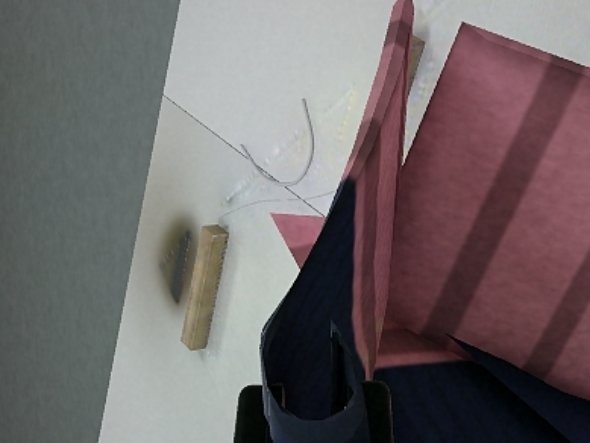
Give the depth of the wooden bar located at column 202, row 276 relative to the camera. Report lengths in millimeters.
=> About 1292 millimeters from the camera.
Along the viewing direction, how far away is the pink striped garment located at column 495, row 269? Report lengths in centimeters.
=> 21.2 centimeters, roughly.
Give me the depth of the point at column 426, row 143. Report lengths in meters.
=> That's 0.200 meters.
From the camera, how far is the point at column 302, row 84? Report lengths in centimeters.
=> It's about 113.8 centimeters away.
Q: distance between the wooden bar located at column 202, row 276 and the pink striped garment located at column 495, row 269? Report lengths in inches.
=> They're about 43.1 inches apart.
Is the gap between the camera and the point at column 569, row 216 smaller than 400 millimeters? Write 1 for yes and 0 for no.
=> 1
